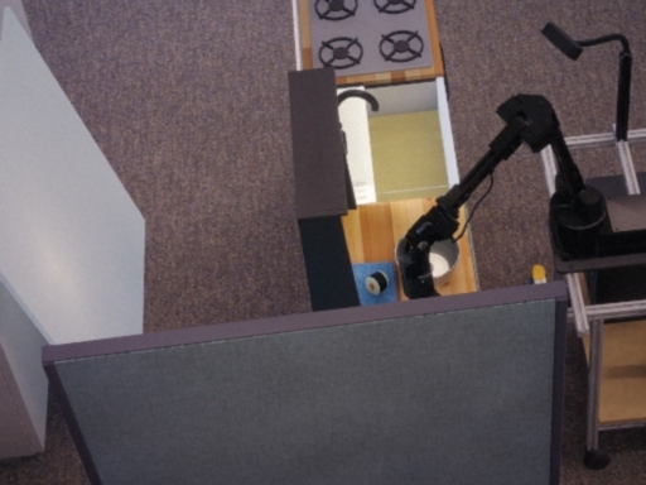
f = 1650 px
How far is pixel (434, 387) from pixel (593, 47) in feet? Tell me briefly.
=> Around 5.1 feet.
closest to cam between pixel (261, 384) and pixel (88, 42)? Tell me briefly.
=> Pixel (261, 384), I think.
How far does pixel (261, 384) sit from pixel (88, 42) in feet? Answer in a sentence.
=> That's roughly 5.9 feet.
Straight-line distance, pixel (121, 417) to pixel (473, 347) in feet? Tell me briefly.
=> Just about 2.0 feet.
